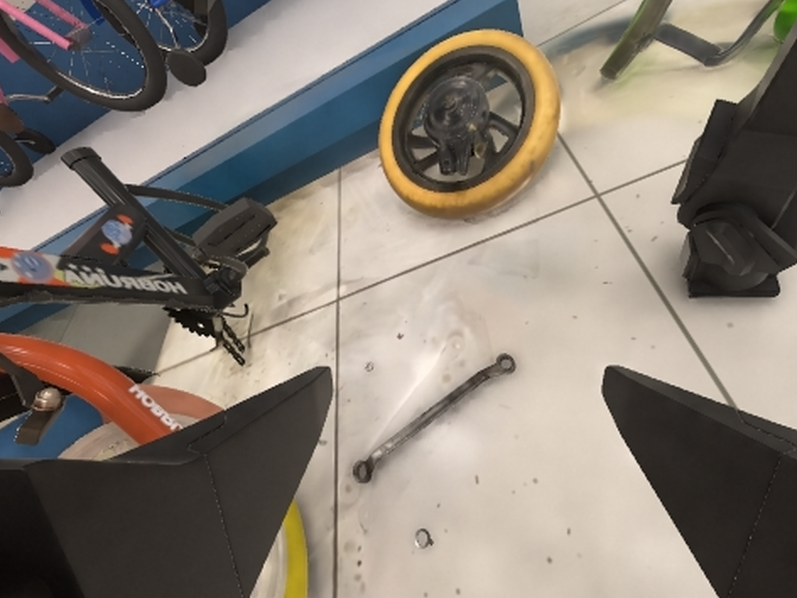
Prompt: am i left of the metal wrench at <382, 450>
1) No
2) Yes
Response: 1

Prompt: does the gripper need to shift left to line up with the point at <791, 304>
1) Yes
2) No
Response: 2

Prompt: What is the lateral distance, with direction, from the gripper tips to the point at <671, 325>?
1) 21 cm to the left
2) 21 cm to the right
Response: 2

Prompt: Check the distance from my fingertips to the yellow tire wheel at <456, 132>.
1) 29 cm
2) 43 cm
Response: 2

Prompt: I'm trying to aim at the point at <176, 418> — tell me the sideways and up/down shift.
1) 25 cm to the right, then 14 cm up
2) 25 cm to the right, then 14 cm down
3) 25 cm to the left, then 14 cm up
4) 25 cm to the left, then 14 cm down
Response: 4

Prompt: The point at <791, 304>: how far in front of the fingers, along the direction the hand points?
1) 10 cm
2) 35 cm
3) 19 cm
4) 5 cm
Response: 3

